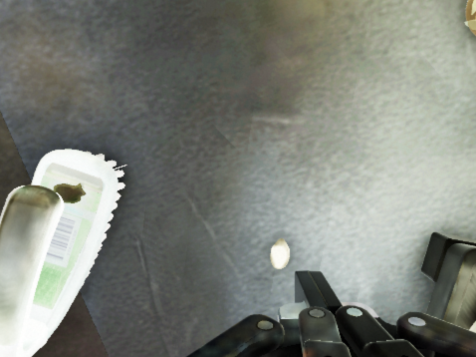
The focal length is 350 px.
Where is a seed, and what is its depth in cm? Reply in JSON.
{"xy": [281, 258], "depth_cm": 20.8}
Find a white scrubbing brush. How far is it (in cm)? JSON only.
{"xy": [60, 221], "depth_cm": 17.7}
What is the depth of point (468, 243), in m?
0.192
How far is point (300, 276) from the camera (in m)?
0.156
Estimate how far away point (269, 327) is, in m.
0.113
